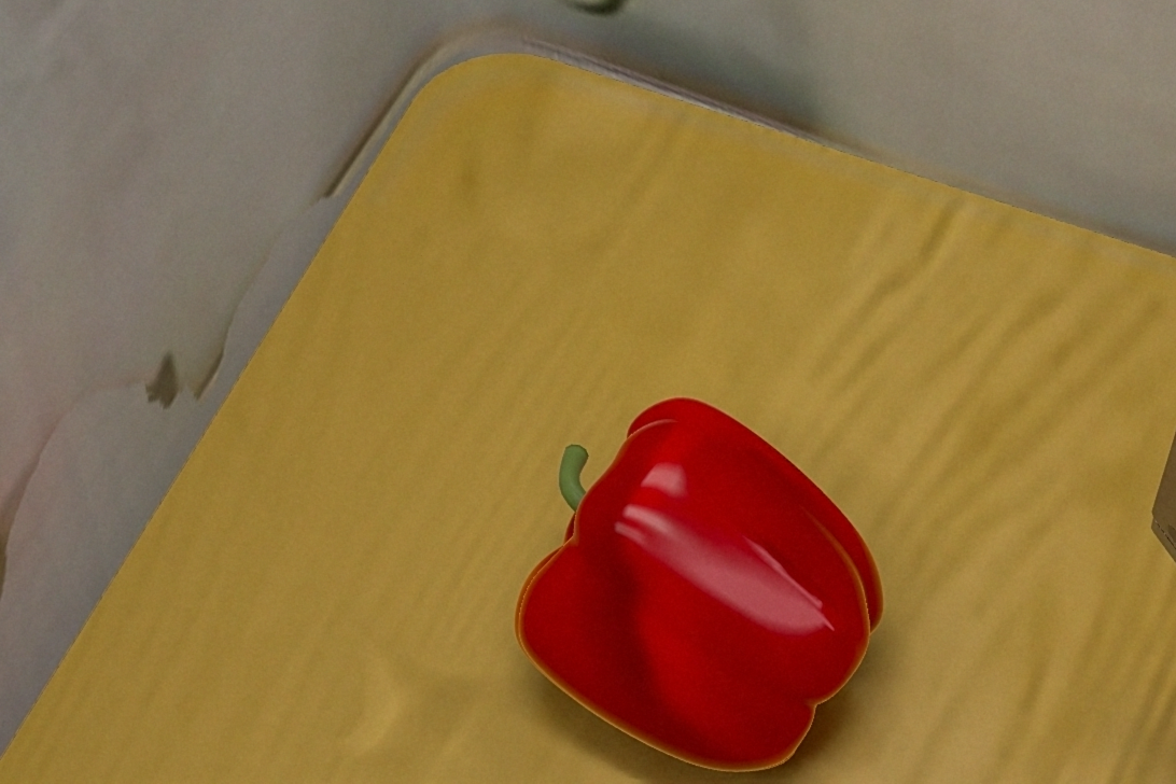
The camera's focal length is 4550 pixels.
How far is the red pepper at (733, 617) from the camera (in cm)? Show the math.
Actual size ≈ 8.6 cm
Opposite edges: (558, 486), (835, 694)
Size in the image = √((835 - 558)² + (694 - 486)²) = 346 px
Depth = focal length · actual size / size in the image = 4550 · 8.6 / 346 = 113.1 cm
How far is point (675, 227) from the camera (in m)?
1.24
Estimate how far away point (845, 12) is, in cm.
121.4
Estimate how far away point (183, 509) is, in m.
1.18
